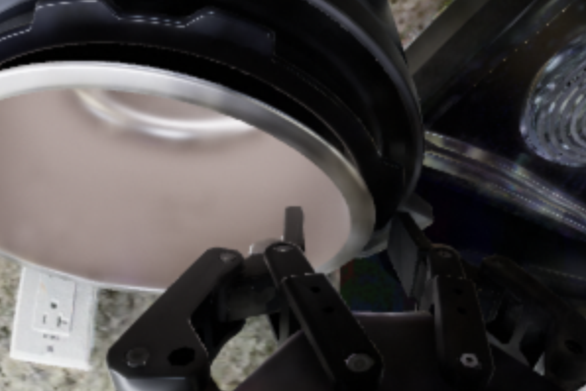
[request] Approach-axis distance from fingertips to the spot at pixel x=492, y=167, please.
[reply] 20.2 centimeters.
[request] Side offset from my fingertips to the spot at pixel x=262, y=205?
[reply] Left: 4.0 centimeters.
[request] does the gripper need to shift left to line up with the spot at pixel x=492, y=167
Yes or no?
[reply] No.
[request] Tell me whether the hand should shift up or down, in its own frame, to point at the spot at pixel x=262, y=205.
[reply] Down.
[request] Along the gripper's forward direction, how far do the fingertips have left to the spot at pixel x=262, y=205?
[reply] 7.3 centimeters.
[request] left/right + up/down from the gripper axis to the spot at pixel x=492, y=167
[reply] Right: 19.4 centimeters; down: 2.9 centimeters.
